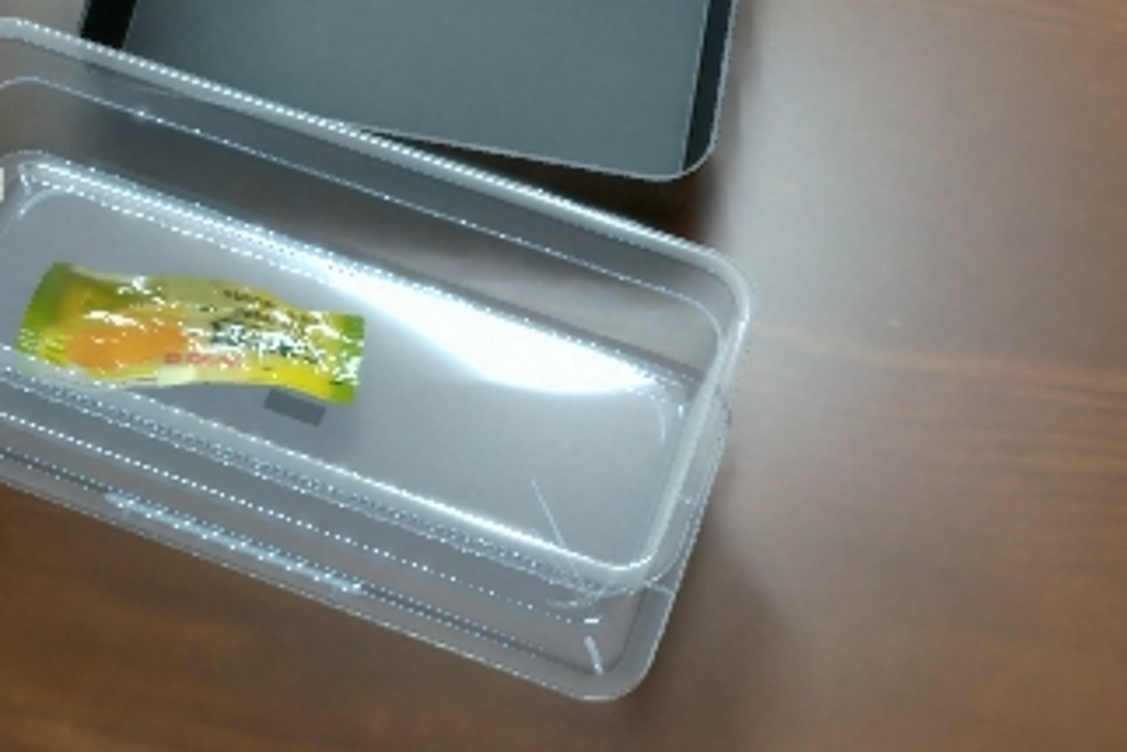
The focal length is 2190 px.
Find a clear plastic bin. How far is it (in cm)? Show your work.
Location: (432, 470)
Opposite edges: (224, 503), (354, 129)
Span in the image = √((354 - 224)² + (503 - 129)²) = 396 px
Physical span ≈ 15.0 cm
Depth = focal length × physical span / span in the image = 2190 × 15.0 / 396 = 83.0 cm
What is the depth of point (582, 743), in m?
0.815
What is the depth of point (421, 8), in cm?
96.2
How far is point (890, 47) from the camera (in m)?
0.957
